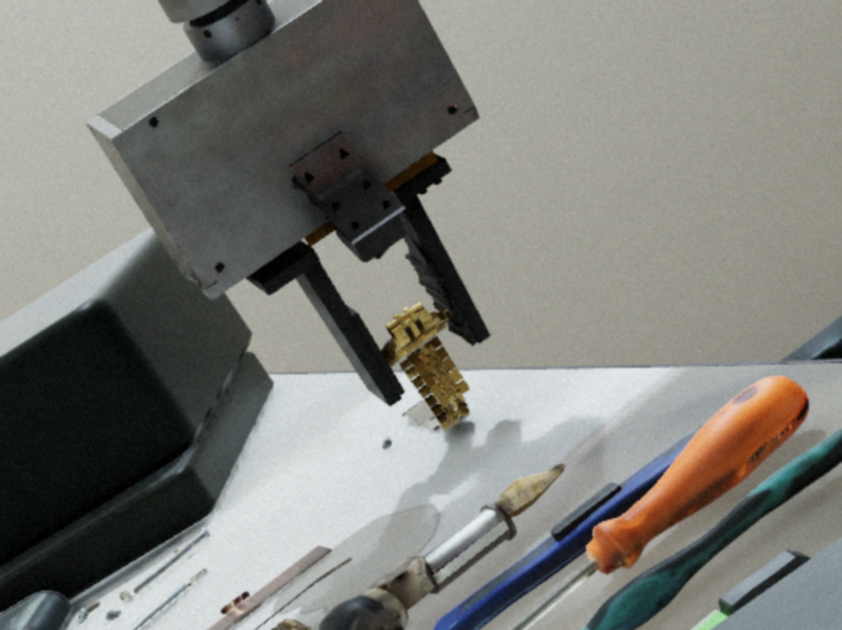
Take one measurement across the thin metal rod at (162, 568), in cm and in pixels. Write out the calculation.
Actual span ≈ 5.0 cm
Edges: (135, 593), (207, 530)
Apparent span = √((207 - 135)² + (593 - 530)²) = 96 px
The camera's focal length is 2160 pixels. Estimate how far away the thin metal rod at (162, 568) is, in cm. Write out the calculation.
Distance from the camera = focal length · actual span / apparent span = 2160 · 5.0 / 96 = 112.5 cm
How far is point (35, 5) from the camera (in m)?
2.63
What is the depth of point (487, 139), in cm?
278.6
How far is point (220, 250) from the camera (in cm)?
90.5
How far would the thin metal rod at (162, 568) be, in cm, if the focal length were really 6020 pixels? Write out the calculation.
Distance from the camera = focal length · actual span / apparent span = 6020 · 5.0 / 96 = 313.5 cm
